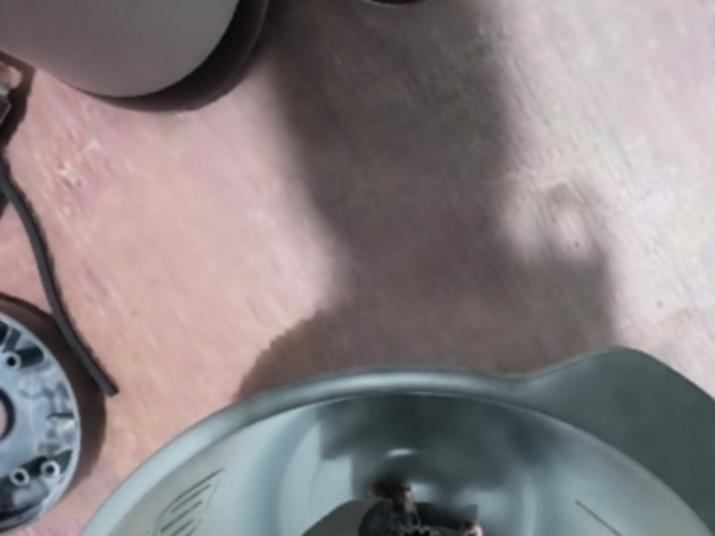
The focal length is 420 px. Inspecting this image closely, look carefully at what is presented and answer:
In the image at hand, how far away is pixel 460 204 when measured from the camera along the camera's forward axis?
0.179 metres

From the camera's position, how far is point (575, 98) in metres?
0.173

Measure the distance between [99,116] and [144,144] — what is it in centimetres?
2.1

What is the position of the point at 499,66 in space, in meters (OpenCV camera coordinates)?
(0.062, -0.080, 0.177)

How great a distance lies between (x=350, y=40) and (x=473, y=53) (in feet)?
0.166

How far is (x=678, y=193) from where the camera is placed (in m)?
0.167

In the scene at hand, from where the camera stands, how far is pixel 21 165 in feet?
0.664

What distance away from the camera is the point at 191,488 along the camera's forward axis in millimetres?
123

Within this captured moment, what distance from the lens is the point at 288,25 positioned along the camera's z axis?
18.8 cm

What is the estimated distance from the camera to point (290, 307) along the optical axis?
188mm

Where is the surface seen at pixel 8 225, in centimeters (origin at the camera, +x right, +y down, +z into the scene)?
(-14.4, -1.5, 20.4)

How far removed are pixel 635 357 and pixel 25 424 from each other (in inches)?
9.48

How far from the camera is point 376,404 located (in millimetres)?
181

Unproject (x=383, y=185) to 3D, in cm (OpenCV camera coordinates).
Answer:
(1.5, -3.2, 18.3)

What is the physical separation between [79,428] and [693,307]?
0.872ft

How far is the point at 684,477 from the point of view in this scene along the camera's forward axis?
78mm

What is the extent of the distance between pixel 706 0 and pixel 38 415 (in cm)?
33.1

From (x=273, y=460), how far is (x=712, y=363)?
0.650ft
